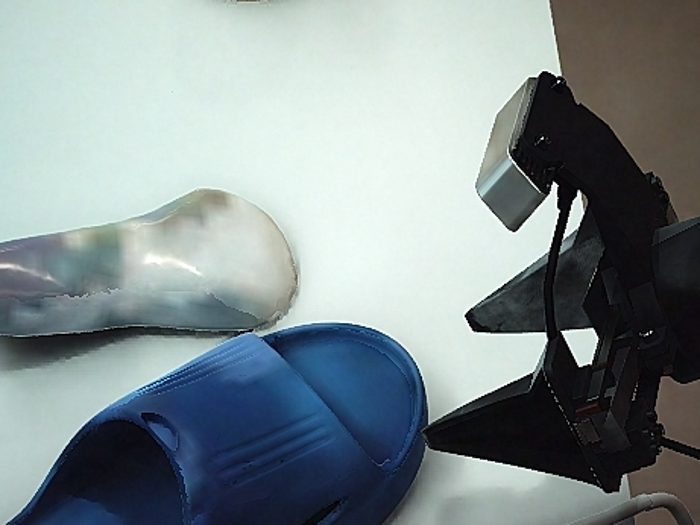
3 ft: is pixel (576,106) farther than that from the camera?

Yep.

Seen from the camera, which is farther off, pixel (495,164) or pixel (425,178)?

pixel (425,178)

Which is nearer to the camera, would you say: pixel (681,446) or pixel (18,146)?

pixel (681,446)

i need the depth for pixel (272,399)
Use feet. No need to be exact. Just the number.

5

